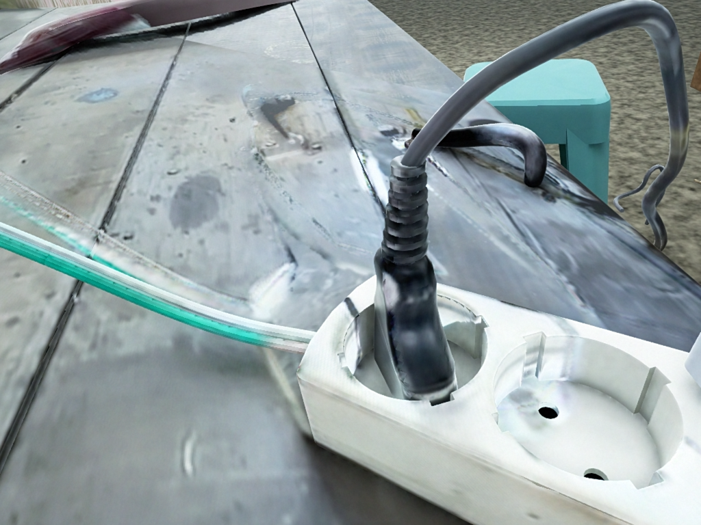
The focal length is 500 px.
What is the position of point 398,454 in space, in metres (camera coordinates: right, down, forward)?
(0.011, 0.045, 0.117)

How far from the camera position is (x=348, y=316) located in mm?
139

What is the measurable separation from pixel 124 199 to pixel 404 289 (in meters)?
0.216

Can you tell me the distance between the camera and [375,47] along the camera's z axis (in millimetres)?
476

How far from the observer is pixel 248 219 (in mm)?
243

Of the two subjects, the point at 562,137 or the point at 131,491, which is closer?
the point at 131,491

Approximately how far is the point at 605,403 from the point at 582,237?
9.4 centimetres

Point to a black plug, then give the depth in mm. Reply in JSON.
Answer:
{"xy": [398, 342], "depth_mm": 115}

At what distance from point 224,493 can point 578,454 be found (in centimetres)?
9.0

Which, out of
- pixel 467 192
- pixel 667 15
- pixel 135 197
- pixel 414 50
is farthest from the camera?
pixel 414 50

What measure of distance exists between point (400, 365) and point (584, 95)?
0.753 m

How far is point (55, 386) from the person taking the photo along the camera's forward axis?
169 millimetres

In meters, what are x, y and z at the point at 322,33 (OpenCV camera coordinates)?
(-0.031, -0.253, 0.548)

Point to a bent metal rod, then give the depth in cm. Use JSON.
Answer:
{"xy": [464, 137], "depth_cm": 26.4}

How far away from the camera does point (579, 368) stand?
13.0 centimetres

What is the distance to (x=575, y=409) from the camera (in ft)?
0.416

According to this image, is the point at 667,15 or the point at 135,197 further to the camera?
the point at 135,197

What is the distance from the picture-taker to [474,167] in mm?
261

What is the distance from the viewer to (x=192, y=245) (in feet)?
0.753
